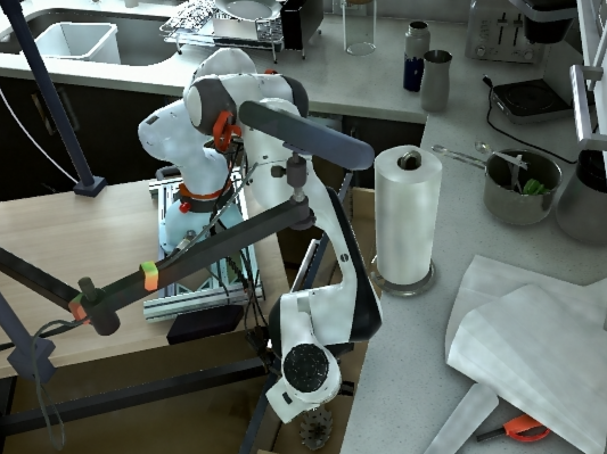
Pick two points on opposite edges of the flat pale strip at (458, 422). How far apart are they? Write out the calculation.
Physical size ≈ 4.3 cm
Edge pixels: (450, 416), (472, 432)
Size in pixels = √((472 − 450)² + (432 − 416)²) = 27 px
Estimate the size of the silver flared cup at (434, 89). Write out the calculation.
Physical size ≈ 17.5 cm
Edge pixels: (433, 112), (437, 50)
Size in pixels = √((437 − 433)² + (112 − 50)²) = 62 px
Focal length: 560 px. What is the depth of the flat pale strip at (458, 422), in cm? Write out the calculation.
Distance from the camera = focal length × physical size ÷ size in pixels = 560 × 4.3 ÷ 27 = 89.2 cm
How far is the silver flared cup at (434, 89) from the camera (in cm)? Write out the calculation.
Distance from the camera = focal length × physical size ÷ size in pixels = 560 × 17.5 ÷ 62 = 158.1 cm
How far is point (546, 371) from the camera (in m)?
0.947
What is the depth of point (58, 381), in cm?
206.5
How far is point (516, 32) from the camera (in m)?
1.757
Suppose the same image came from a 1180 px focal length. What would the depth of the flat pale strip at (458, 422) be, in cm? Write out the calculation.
Distance from the camera = focal length × physical size ÷ size in pixels = 1180 × 4.3 ÷ 27 = 187.9 cm
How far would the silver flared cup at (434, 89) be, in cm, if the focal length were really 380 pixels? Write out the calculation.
Distance from the camera = focal length × physical size ÷ size in pixels = 380 × 17.5 ÷ 62 = 107.3 cm
